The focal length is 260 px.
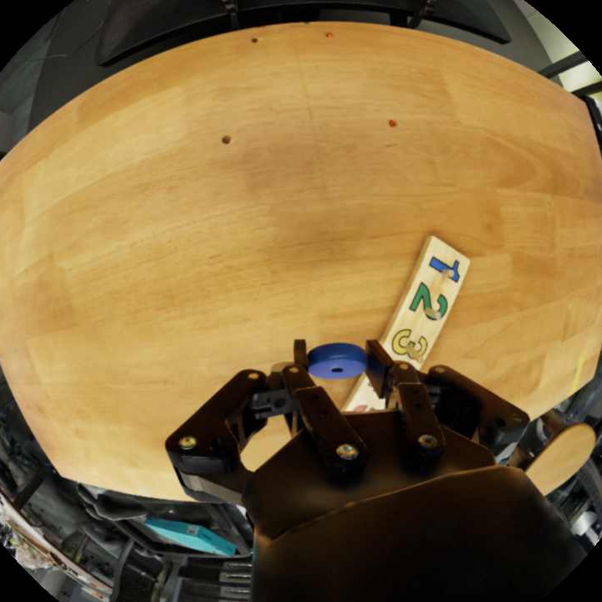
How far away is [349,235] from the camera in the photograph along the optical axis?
0.23m

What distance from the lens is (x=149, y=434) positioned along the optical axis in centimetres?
26.6

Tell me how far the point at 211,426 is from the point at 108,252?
0.787 feet

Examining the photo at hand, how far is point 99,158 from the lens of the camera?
195 mm

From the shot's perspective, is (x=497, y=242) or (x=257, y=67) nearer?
(x=257, y=67)

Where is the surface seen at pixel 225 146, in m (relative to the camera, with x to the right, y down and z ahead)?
(-0.069, -0.142, 0.205)

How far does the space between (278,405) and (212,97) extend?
27.0 cm

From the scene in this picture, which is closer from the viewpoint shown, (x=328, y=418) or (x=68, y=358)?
(x=328, y=418)

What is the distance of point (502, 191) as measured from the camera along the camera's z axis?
22.2 cm

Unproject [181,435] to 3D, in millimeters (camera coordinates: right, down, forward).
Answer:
(-39, 43, 71)

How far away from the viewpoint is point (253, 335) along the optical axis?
0.24 metres

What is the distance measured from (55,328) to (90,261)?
0.385ft

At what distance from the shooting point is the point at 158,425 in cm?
26.3

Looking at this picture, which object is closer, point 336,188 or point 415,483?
point 415,483

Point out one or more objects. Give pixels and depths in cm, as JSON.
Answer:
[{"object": "wooden peg board", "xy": [405, 327], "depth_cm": 23.6}, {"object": "blue ring", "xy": [328, 363], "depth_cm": 14.4}]

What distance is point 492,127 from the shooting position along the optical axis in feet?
0.67

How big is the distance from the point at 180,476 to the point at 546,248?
0.43m

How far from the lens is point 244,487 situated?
0.197ft
